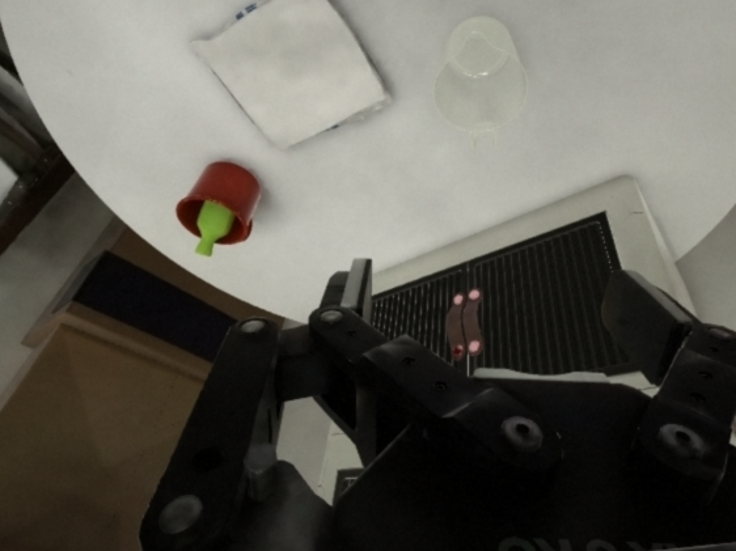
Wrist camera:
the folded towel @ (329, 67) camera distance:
0.436 m
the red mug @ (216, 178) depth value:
0.565 m
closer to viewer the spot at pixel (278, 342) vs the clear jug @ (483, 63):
the spot at pixel (278, 342)
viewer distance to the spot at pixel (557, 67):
0.413 m
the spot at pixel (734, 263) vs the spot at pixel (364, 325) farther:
the spot at pixel (734, 263)
